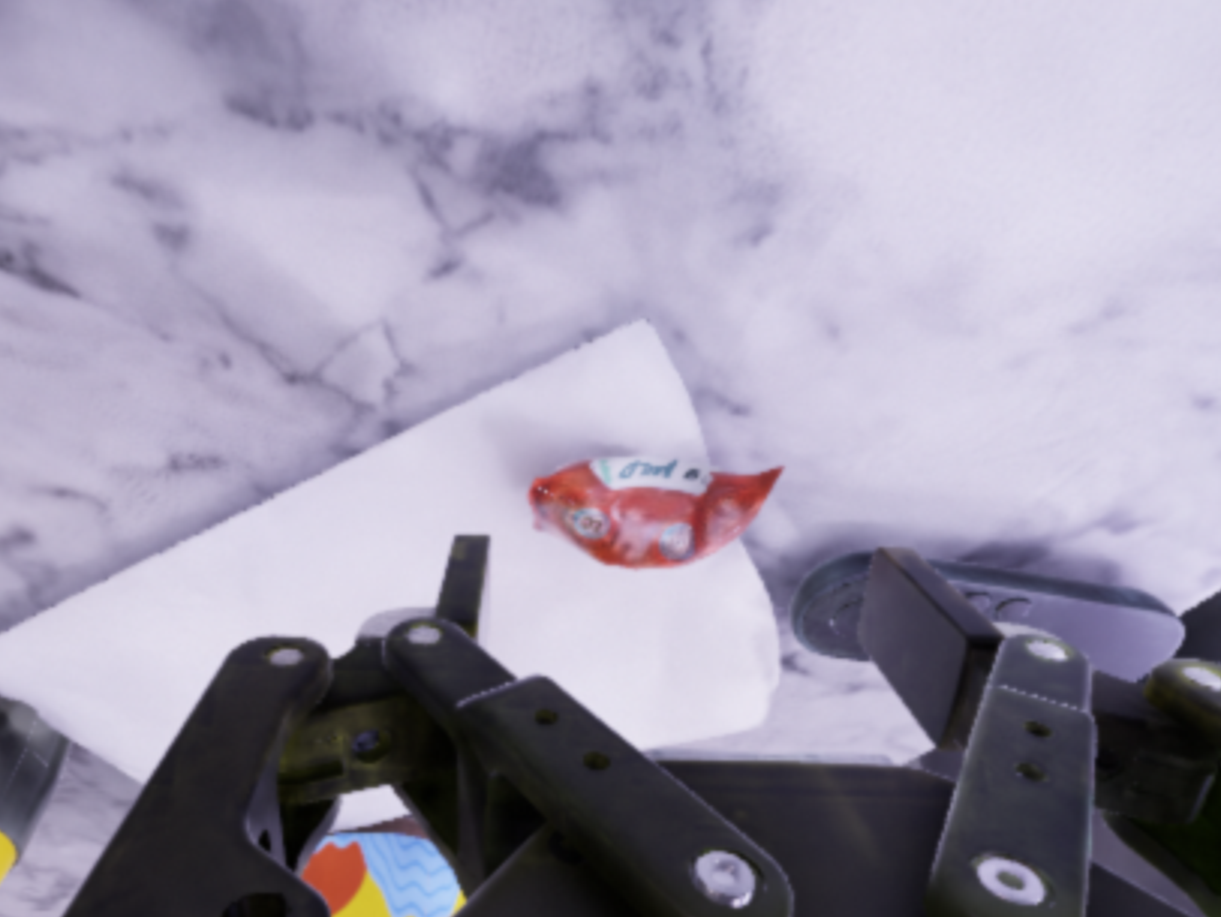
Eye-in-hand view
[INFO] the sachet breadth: 0.03 metres
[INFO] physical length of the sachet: 0.05 metres
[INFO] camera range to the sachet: 0.18 metres
